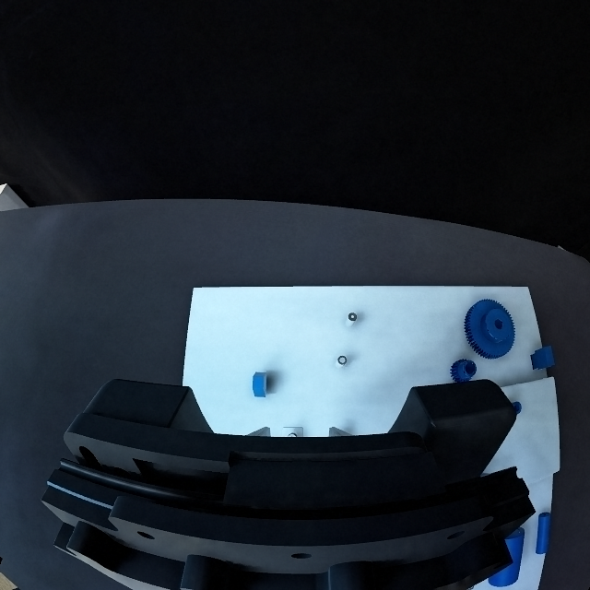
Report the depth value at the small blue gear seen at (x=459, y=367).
23.8 cm.
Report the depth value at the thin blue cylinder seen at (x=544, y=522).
16.4 cm.
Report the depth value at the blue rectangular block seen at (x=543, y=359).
22.6 cm.
